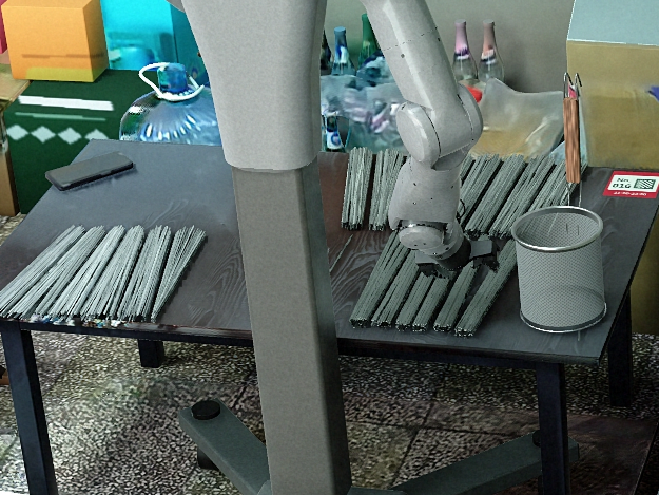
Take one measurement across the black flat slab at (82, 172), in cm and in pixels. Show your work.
True size ≈ 16.6 cm
Edges: (50, 182), (129, 159)
Apparent size = √((129 − 50)² + (182 − 159)²) = 82 px
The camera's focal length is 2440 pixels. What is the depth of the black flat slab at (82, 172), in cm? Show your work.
Depth = focal length × true size ÷ apparent size = 2440 × 16.6 ÷ 82 = 494.0 cm
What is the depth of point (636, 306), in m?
5.067
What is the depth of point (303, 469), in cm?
418.1
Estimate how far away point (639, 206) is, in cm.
454.9
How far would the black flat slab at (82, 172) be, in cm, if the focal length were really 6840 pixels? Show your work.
Depth = focal length × true size ÷ apparent size = 6840 × 16.6 ÷ 82 = 1384.7 cm
